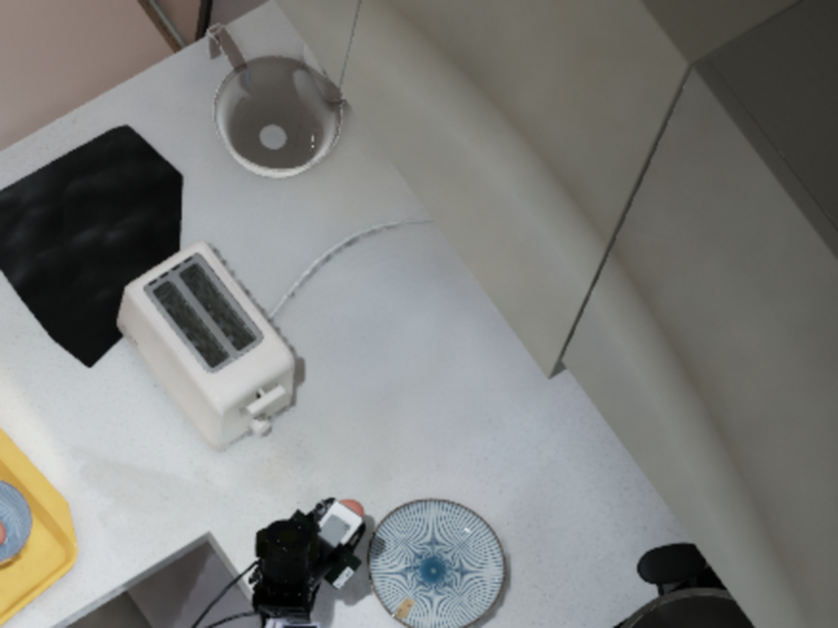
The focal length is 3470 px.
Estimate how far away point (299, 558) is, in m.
4.197
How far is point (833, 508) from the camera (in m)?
3.342
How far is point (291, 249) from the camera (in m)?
4.630
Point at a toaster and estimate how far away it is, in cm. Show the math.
Pixel: (203, 314)
Edges: (151, 269), (269, 425)
Span in the image = sqrt((269 - 151)**2 + (425 - 269)**2) = 196 px
Actual span ~ 25.6 cm
Depth = focal length * actual span / span in the image = 3470 * 25.6 / 196 = 453.2 cm
